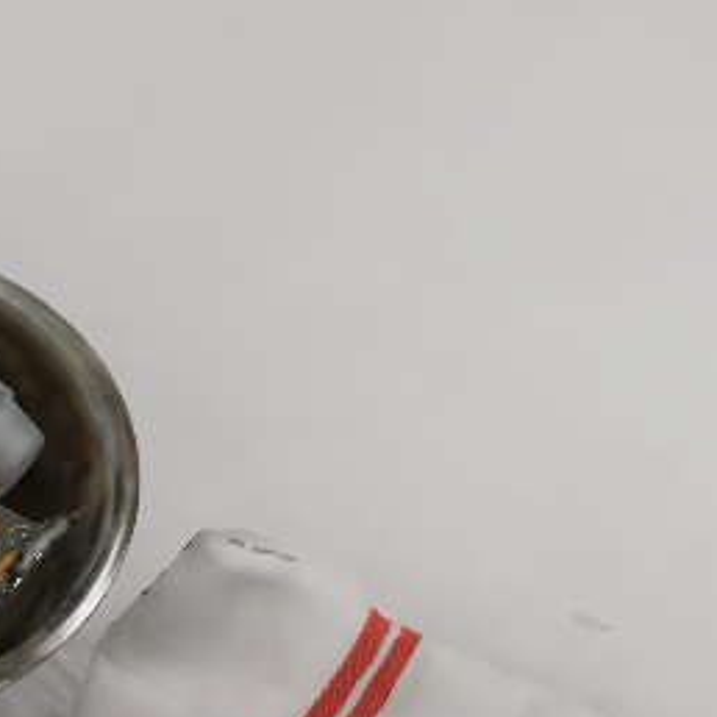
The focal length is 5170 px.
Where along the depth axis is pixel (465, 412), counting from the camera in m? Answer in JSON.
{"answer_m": 1.82}
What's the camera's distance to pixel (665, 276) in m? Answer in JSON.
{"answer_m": 1.87}
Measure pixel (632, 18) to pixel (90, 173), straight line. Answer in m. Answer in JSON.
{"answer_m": 0.22}
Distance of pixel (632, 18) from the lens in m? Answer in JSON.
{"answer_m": 1.94}
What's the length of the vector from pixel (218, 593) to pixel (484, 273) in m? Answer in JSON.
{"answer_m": 0.23}
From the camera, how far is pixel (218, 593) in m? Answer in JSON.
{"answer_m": 1.68}
